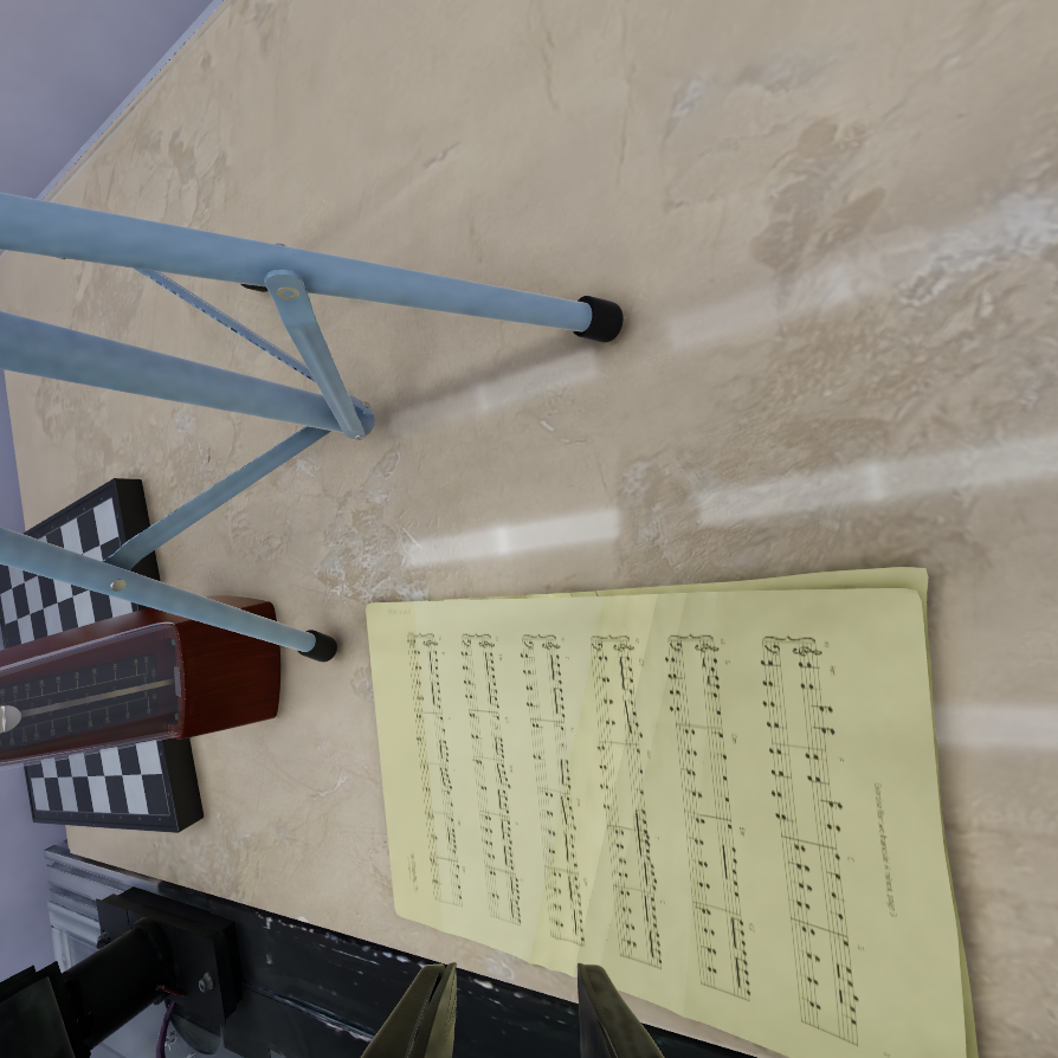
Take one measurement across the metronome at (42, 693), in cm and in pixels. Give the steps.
Real span: about 6.1 cm
Opposite edges: (35, 657), (57, 760)
Span in the image = sqrt((57 - 35)^2 + (760 - 657)^2) = 105 px
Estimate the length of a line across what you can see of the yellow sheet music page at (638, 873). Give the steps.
Real span: about 30.1 cm
Opposite edges: (391, 882), (946, 864)
Span in the image = sqrt((946 - 391)^2 + (882 - 864)^2) = 555 px
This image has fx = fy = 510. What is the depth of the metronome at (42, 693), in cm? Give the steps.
Depth = focal length * real span / span in the image = 510 * 6.1 / 105 = 29.6 cm
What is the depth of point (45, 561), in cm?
19.7
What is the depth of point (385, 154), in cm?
32.0
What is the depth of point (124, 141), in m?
0.457
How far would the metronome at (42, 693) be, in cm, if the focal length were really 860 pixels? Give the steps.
Depth = focal length * real span / span in the image = 860 * 6.1 / 105 = 50.0 cm
